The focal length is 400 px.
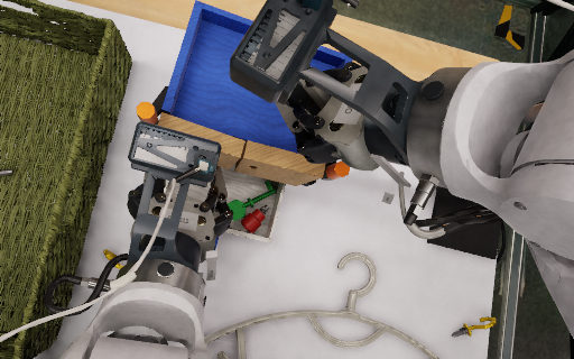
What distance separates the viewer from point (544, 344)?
1.402 m

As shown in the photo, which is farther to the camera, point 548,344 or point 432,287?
point 548,344

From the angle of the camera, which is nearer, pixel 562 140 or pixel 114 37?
pixel 562 140

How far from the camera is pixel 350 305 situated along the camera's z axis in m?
0.573

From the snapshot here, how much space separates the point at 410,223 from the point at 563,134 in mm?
91

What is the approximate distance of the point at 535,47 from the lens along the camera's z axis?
1.451 metres

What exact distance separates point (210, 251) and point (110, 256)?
20.5 centimetres

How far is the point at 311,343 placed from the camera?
0.571 metres

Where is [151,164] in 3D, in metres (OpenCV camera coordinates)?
(-0.104, -0.012, 0.305)

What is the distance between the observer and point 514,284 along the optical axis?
137.2cm

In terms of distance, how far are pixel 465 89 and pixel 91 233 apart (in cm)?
48.1

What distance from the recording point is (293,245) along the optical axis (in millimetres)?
577

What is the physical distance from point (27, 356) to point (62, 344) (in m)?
0.084

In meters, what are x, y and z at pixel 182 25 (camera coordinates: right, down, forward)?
(-0.154, -0.227, 0.585)

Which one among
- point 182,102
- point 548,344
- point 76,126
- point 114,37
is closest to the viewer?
point 182,102

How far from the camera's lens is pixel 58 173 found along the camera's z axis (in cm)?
50.8

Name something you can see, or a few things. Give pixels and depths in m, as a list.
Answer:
- green toy [237,210]: 0.536 m
- cup hook [465,328]: 0.615 m

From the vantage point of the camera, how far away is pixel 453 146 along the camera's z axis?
0.695 ft
